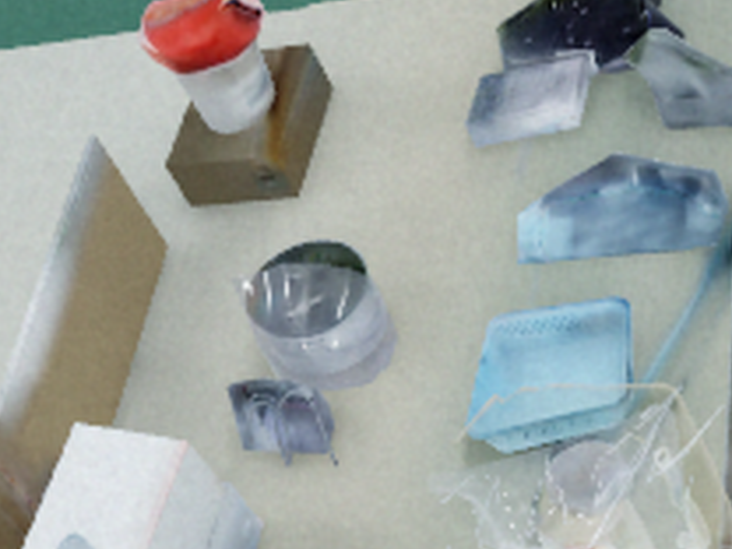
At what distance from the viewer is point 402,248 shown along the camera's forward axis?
3.062 metres

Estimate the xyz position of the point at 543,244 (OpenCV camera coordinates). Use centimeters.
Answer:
(30.4, -5.1, 291.4)

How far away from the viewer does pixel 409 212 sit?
122.69 inches

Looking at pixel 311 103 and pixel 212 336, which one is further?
pixel 311 103

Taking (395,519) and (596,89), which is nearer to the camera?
(395,519)

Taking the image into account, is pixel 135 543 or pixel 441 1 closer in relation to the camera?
pixel 135 543

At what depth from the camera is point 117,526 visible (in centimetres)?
246.2

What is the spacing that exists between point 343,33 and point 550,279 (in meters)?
0.912

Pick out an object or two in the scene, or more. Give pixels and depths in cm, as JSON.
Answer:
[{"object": "dark bag", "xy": [571, 22], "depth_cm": 315.2}]

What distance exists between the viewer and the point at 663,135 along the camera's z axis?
9.898 ft

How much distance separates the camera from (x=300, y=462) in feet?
9.211

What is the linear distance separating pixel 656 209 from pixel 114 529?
1053mm

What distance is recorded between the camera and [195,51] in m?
3.066

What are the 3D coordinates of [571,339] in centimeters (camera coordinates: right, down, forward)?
(33.2, 10.5, 273.8)

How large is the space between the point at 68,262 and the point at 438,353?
2.195ft

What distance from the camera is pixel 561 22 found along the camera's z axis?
10.346 ft

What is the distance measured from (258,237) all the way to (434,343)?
0.503m

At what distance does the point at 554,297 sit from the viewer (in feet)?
9.363
